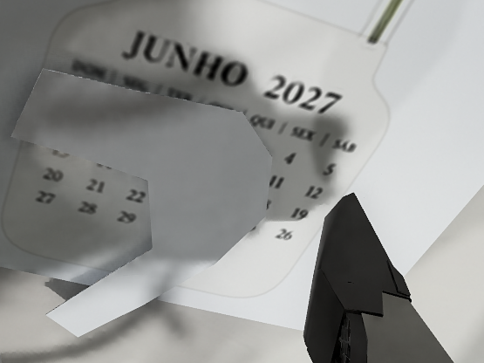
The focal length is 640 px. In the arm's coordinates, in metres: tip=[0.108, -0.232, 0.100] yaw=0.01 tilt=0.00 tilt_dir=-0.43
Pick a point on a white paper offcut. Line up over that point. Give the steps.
White paper offcut: pixel (206, 142)
Spot straight below the gripper: (155, 196)
Error right in the picture ≈ 0.011 m
Error up in the picture ≈ 0.014 m
Picture right, in the arm's axes = (cos(yaw), sin(yaw)) = (cos(0.01), sin(0.01)) = (1.000, 0.010)
Picture up, in the arm's axes = (-sin(yaw), cos(yaw)) = (-0.010, 1.000)
Move = error right × picture right + error up × picture up = 0.011 × (1.000, 0.010) + 0.014 × (-0.010, 1.000) = (0.011, 0.014) m
Target = tip + move = (0.108, -0.232) + (0.011, 0.014) = (0.119, -0.218) m
Distance to move = √(0.011² + 0.014²) = 0.018 m
Lined up before moving (within 0.02 m)? 0.018 < 0.02, so yes
